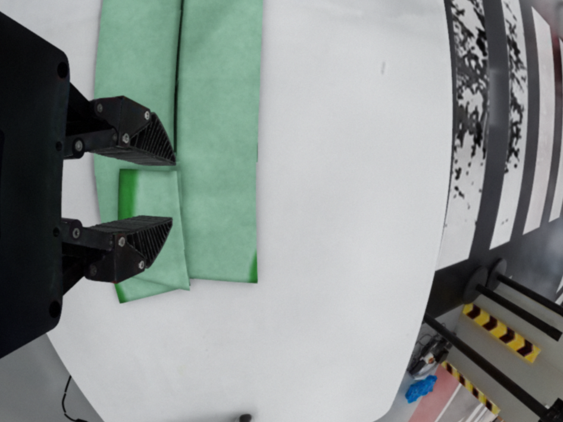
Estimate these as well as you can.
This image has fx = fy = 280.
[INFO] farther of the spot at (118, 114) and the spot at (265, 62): The spot at (265, 62).
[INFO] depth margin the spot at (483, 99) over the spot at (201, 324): 1068mm.
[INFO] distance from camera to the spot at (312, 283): 352mm.
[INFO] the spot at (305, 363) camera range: 396mm.
